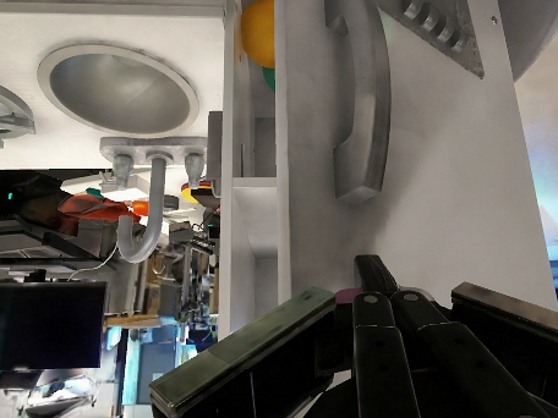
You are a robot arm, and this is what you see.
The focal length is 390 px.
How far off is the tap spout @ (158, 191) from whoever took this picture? About 55.1 centimetres
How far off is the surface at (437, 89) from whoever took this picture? About 26.3 centimetres
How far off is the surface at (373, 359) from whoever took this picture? About 8.4 centimetres
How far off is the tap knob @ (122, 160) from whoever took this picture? About 56.1 centimetres
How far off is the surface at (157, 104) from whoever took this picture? About 53.5 centimetres
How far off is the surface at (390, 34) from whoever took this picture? About 24.8 centimetres
